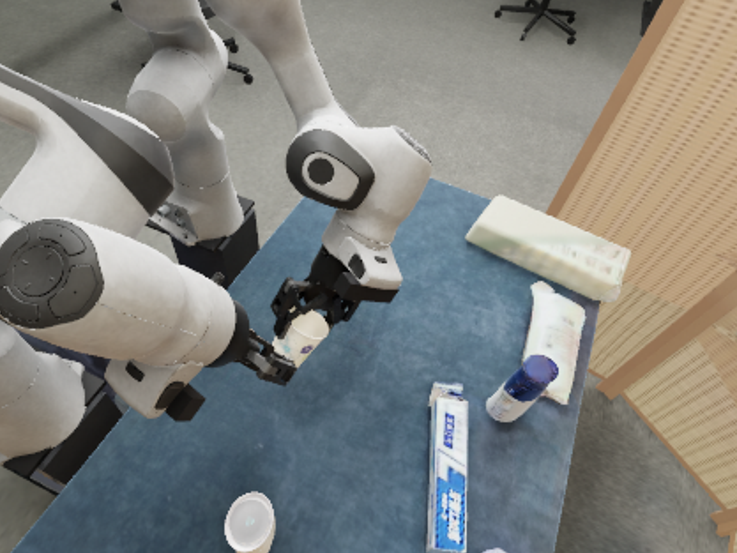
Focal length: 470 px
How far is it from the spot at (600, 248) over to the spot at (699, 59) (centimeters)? 40.9 centimeters.
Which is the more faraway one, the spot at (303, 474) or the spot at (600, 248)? The spot at (600, 248).
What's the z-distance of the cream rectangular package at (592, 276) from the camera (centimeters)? 98.9 centimeters.
